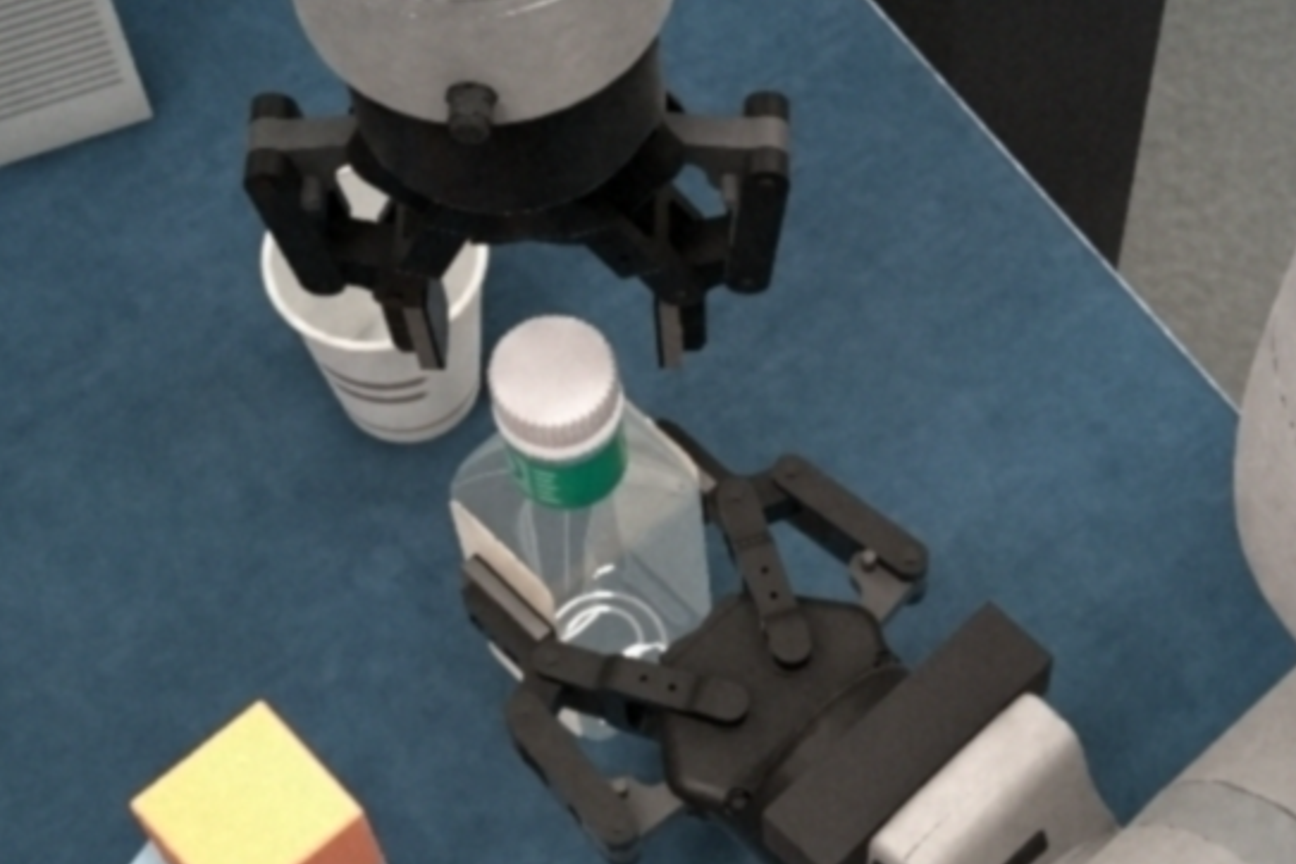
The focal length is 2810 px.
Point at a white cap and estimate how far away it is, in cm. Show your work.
Pixel: (566, 368)
Endpoints: (541, 317), (566, 445)
Apparent span = sqrt((566 - 541)**2 + (445 - 317)**2) = 130 px
True span ~ 3.8 cm
Distance from the camera = focal length * true span / apparent span = 2810 * 3.8 / 130 = 82.1 cm
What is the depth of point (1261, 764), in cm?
72.7
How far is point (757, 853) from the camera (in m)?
0.838
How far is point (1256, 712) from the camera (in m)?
0.755
